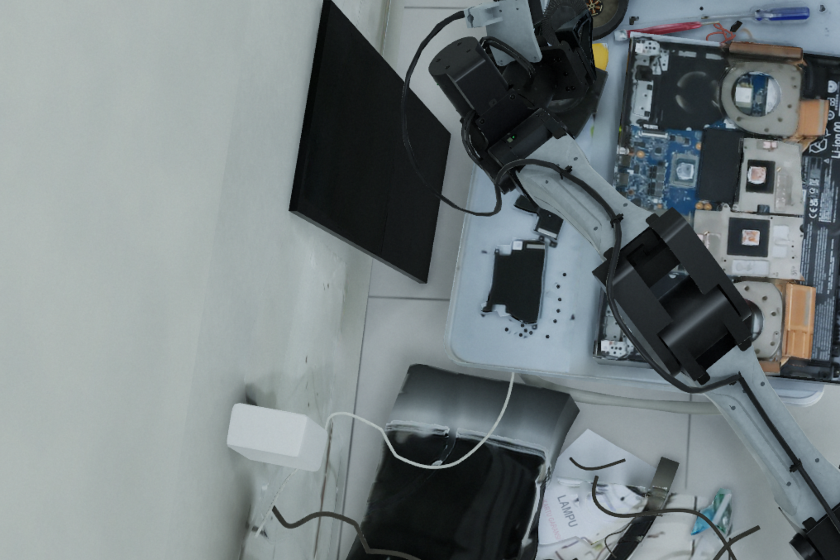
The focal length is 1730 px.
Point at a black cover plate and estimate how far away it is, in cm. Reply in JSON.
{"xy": [513, 261], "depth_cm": 188.0}
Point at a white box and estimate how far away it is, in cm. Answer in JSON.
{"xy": [301, 444], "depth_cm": 166.9}
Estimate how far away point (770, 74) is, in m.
1.867
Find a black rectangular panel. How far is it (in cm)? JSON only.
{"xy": [346, 201], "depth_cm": 194.8}
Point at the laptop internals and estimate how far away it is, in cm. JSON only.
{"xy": [746, 246], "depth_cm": 180.8}
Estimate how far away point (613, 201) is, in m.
1.535
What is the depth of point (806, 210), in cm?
183.0
